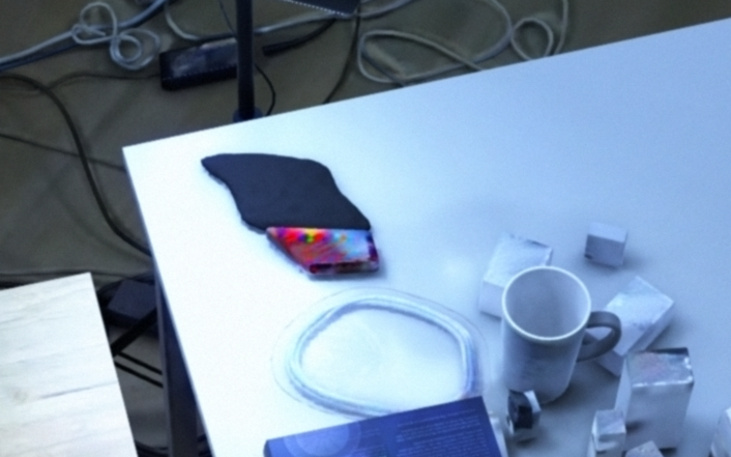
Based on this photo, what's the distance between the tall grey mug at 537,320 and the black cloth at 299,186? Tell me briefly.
My estimate is 0.30 m.
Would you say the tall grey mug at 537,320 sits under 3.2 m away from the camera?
yes
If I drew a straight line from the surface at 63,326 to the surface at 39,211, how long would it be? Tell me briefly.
I get 0.94 m.
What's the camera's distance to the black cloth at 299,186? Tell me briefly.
I'd estimate 2.56 m.
